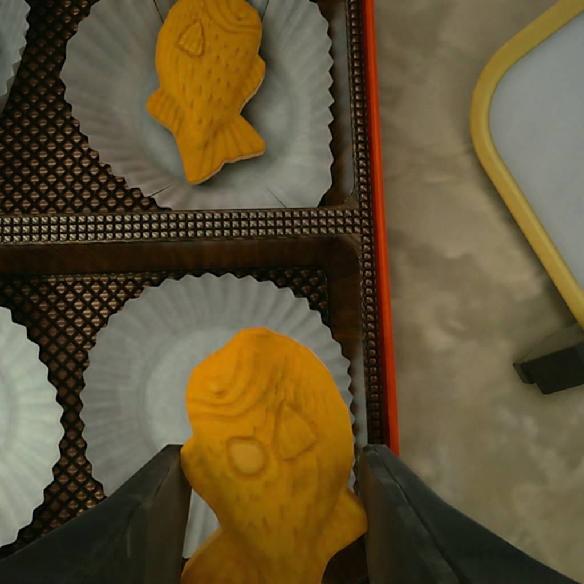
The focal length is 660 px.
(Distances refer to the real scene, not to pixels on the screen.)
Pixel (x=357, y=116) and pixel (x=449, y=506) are 0.121 metres apart.
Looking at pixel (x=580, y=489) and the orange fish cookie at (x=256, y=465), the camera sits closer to the orange fish cookie at (x=256, y=465).
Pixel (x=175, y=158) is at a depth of 0.228 metres.
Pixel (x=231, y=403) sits 0.130 metres from the camera.
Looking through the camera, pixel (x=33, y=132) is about 0.227 metres away.
